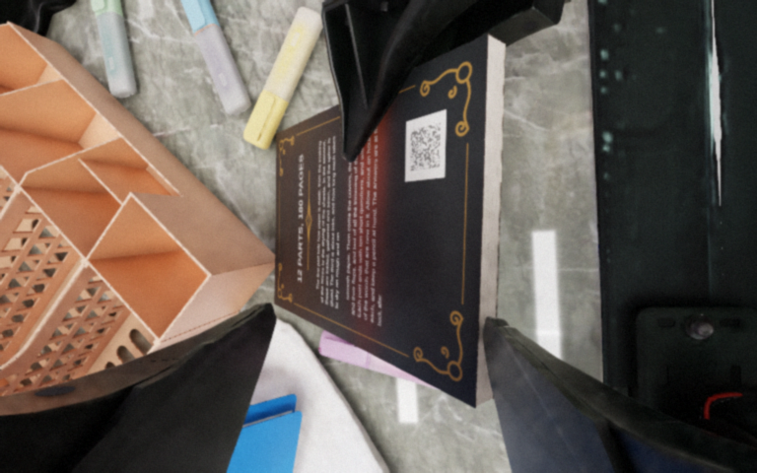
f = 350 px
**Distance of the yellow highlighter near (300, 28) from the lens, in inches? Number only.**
11.2

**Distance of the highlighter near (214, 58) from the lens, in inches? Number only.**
11.9

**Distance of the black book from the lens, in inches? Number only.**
7.1

